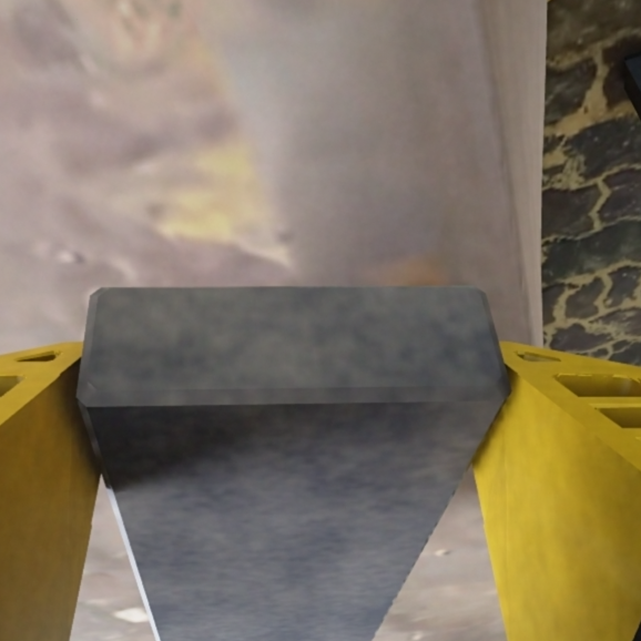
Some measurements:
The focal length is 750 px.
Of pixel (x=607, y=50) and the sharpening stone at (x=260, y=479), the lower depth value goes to the sharpening stone at (x=260, y=479).
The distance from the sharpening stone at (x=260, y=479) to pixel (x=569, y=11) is 923 mm.
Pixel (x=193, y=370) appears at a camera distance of 98 mm.
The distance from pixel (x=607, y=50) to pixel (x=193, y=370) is 984 mm.
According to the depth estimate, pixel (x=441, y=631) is 380 mm from the camera.
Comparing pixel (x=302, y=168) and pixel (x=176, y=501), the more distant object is pixel (x=302, y=168).
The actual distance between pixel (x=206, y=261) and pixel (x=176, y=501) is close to 59 mm.
